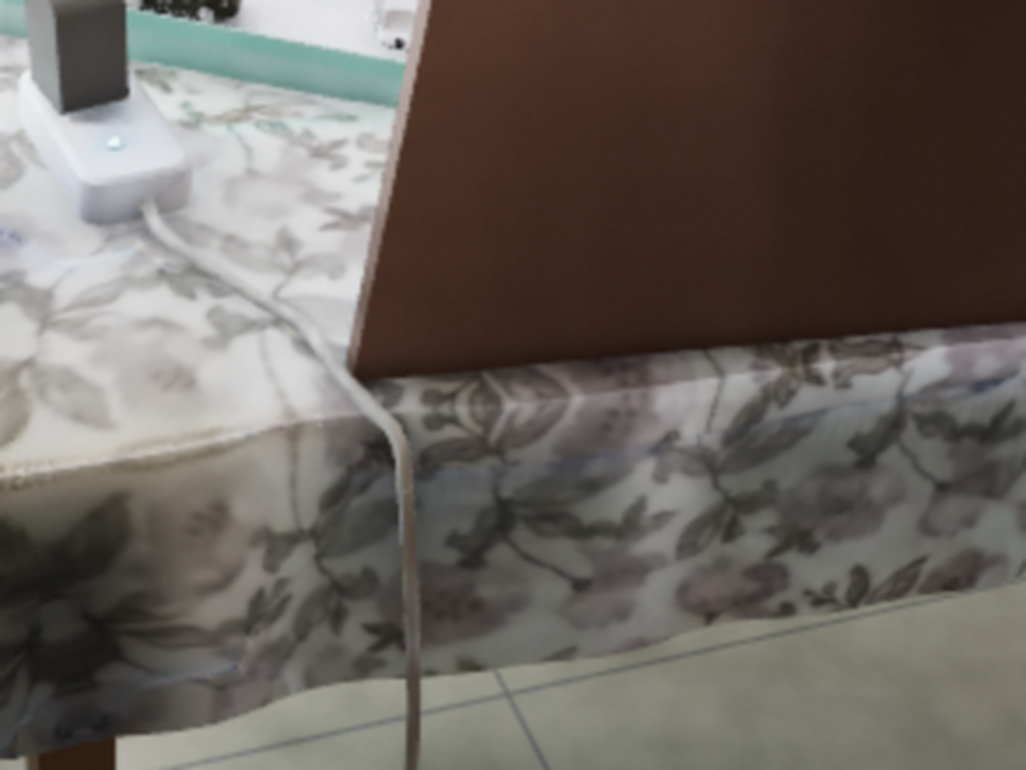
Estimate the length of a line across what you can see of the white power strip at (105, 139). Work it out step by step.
Real span ~ 6.7 cm
Endpoints: (52, 172), (158, 108)
Span in the image = sqrt((158 - 52)**2 + (172 - 108)**2) = 124 px
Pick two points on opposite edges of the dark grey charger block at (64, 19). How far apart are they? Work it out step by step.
Real span ~ 5.3 cm
Endpoints: (28, 23), (126, 15)
Span in the image = sqrt((126 - 28)**2 + (23 - 15)**2) = 98 px
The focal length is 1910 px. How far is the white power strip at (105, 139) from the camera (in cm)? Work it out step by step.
Depth = focal length * real span / span in the image = 1910 * 6.7 / 124 = 103.2 cm
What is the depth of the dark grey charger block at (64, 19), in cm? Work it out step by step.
Depth = focal length * real span / span in the image = 1910 * 5.3 / 98 = 103.3 cm
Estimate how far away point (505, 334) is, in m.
0.930
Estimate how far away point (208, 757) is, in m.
1.692
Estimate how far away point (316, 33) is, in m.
1.169
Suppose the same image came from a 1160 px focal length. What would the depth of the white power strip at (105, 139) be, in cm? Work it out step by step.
Depth = focal length * real span / span in the image = 1160 * 6.7 / 124 = 62.7 cm
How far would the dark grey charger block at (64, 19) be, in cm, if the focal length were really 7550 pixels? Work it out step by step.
Depth = focal length * real span / span in the image = 7550 * 5.3 / 98 = 408.3 cm
